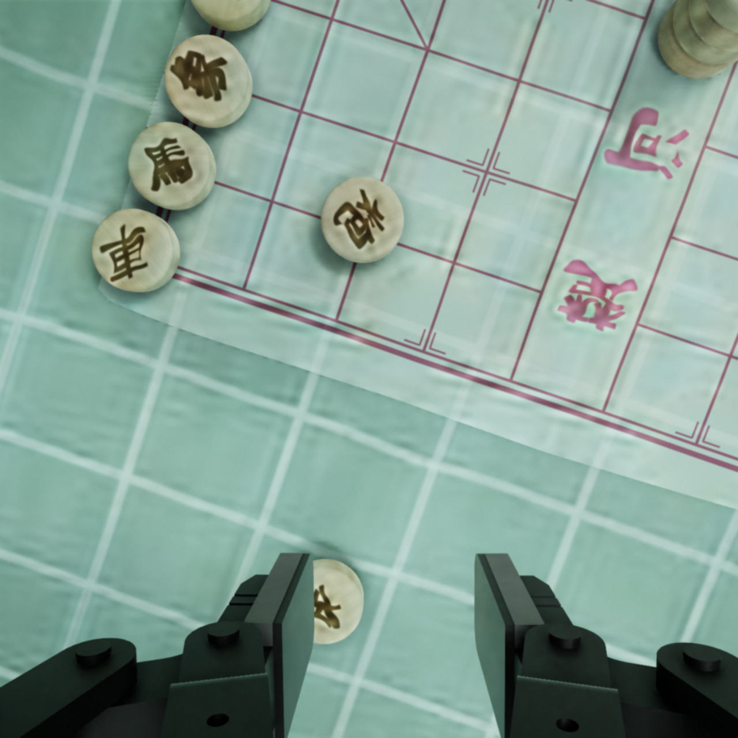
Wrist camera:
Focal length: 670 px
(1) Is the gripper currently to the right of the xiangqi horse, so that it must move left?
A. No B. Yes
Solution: B
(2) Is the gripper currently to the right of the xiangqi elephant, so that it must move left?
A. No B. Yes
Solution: B
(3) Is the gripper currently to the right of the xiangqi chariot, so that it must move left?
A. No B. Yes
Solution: B
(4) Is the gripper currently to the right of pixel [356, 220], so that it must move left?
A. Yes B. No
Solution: A
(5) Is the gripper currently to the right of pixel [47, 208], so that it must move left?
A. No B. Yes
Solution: B
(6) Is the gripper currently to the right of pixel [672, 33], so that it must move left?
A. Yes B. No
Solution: B
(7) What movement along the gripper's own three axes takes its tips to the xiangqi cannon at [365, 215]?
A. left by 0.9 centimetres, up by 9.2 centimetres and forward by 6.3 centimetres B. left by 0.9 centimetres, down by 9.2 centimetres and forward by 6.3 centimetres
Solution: A
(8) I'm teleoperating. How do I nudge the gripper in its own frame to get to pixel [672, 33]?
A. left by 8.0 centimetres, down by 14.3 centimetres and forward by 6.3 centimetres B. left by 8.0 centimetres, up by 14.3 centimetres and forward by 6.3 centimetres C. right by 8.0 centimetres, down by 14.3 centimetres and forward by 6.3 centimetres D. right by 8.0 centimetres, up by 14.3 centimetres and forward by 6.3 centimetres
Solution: D
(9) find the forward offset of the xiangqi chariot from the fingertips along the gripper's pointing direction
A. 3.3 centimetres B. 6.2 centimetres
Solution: B
